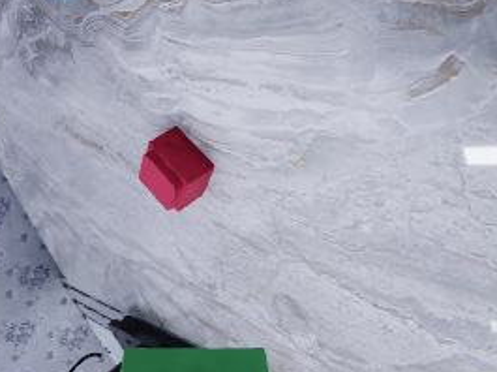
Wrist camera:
Operator: To pick up the red toy brick at (175, 177), how wide is it across? I need it in millimeters.
Robot: 42
Operator: What depth would a depth sensor at the camera report for the red toy brick at (175, 177)? I need it in millimeters.
Robot: 272
